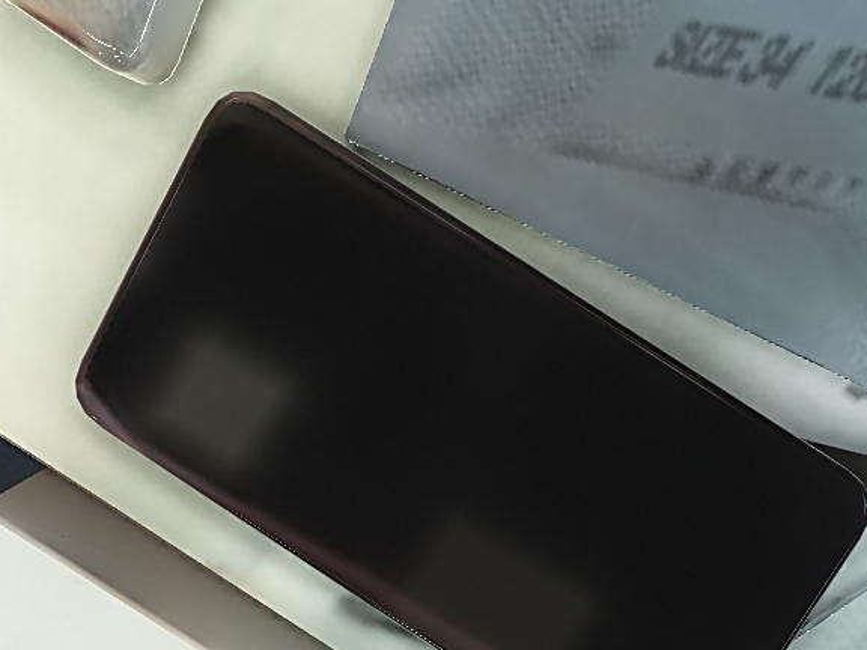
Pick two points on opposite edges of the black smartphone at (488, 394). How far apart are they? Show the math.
Actual size ≈ 7.5 cm
Edge pixels: (355, 595), (561, 285)
Size in pixels = √((561 − 355)² + (595 − 285)²) = 372 px
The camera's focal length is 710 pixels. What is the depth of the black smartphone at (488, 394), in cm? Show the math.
Distance from the camera = focal length × actual size / size in pixels = 710 × 7.5 / 372 = 14.3 cm
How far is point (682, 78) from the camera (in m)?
0.14
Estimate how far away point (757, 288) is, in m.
0.14
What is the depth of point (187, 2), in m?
0.13
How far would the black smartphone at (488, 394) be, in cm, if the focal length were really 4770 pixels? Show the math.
Distance from the camera = focal length × actual size / size in pixels = 4770 × 7.5 / 372 = 96.2 cm
